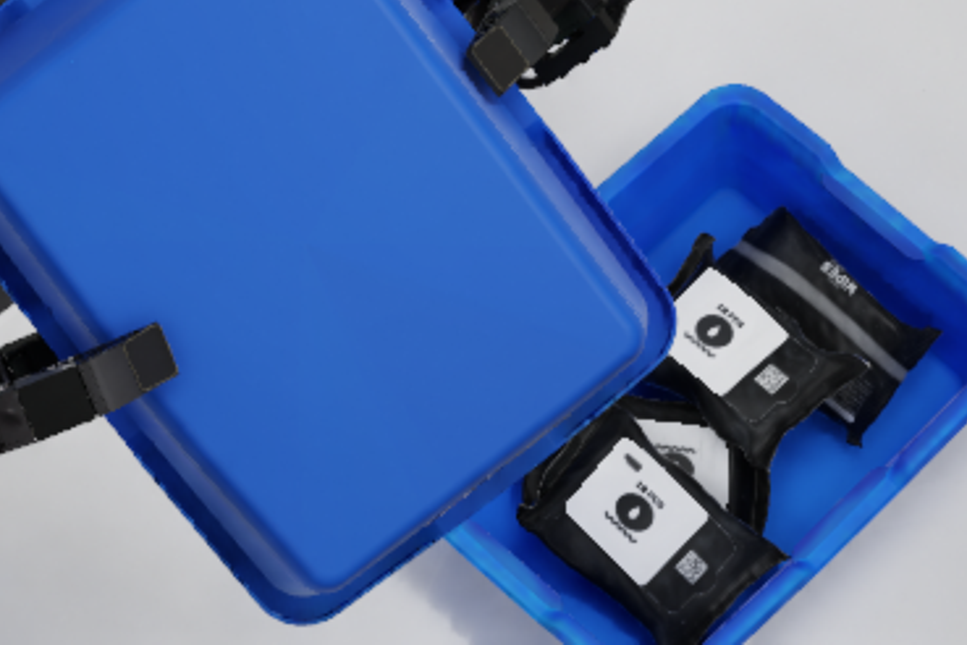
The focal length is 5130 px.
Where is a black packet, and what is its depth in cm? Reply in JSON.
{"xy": [614, 544], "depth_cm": 280.7}
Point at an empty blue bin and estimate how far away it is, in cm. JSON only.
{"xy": [218, 35], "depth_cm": 227.3}
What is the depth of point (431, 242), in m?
2.294
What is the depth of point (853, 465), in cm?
287.4
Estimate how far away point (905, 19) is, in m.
3.003
